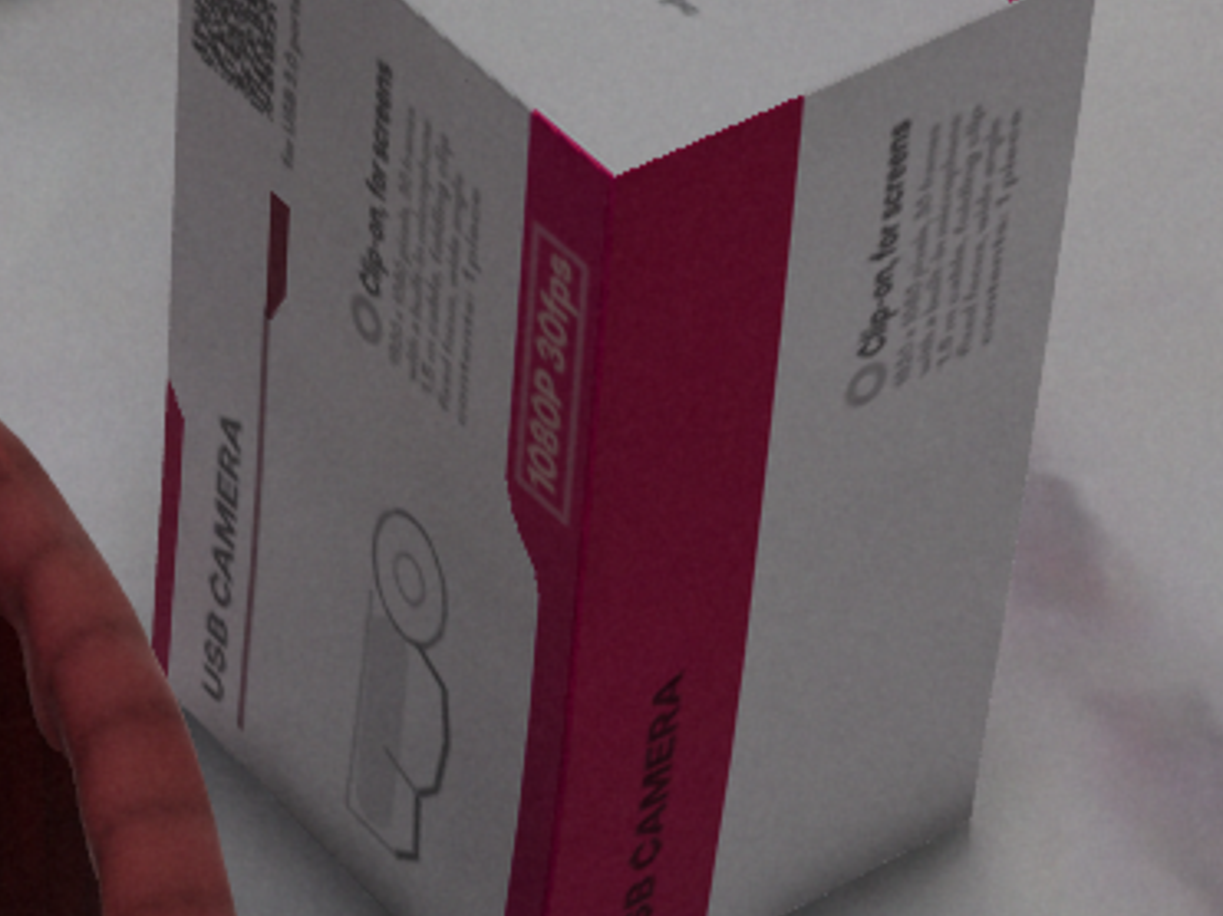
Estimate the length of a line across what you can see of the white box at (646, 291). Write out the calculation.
True size ≈ 10.0 cm
Endpoints: (172, 274), (1051, 307)
Size in pixels = √((1051 − 172)² + (307 − 274)²) = 880 px
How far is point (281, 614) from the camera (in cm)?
66.6
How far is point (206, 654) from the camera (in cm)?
68.4
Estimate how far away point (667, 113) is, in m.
0.585
